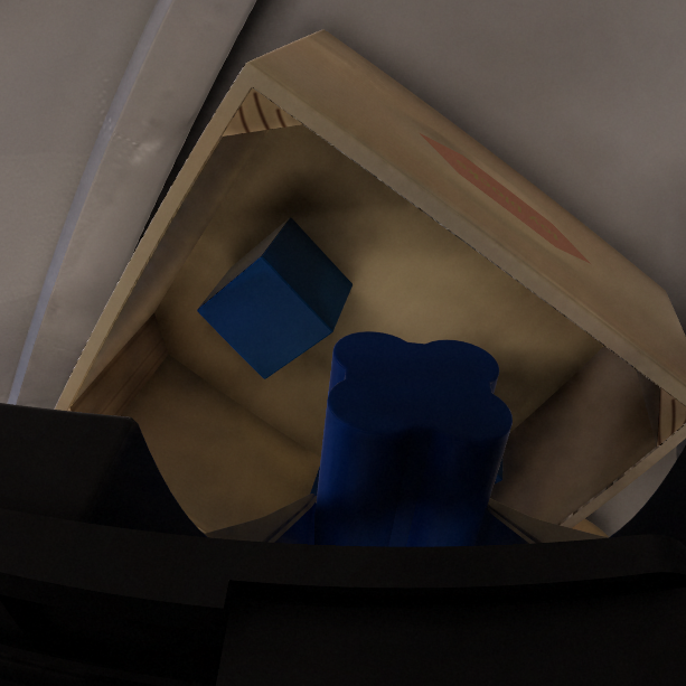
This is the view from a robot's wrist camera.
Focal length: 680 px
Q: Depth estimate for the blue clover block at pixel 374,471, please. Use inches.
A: 4.9 inches.
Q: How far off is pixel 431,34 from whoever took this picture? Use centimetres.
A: 16.8 centimetres.
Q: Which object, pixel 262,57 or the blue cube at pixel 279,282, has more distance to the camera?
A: The blue cube at pixel 279,282.
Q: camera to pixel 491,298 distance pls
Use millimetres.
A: 202 millimetres.
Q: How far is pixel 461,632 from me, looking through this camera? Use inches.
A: 1.4 inches.
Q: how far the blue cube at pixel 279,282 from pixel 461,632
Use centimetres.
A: 15.0 centimetres.
